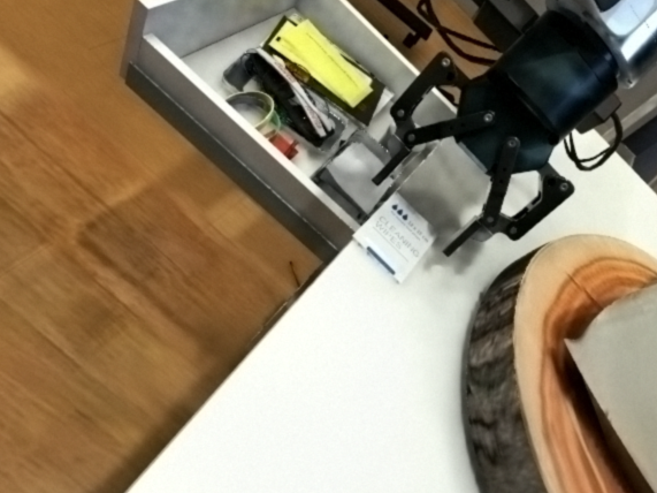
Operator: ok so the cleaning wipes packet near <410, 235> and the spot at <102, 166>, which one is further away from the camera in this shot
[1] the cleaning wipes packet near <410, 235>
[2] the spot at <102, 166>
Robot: 2
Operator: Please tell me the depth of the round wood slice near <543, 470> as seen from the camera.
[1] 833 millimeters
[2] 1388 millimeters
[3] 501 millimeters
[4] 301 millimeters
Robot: 4
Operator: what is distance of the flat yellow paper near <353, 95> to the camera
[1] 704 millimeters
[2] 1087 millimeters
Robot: 1
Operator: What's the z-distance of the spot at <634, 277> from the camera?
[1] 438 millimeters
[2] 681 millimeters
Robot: 1
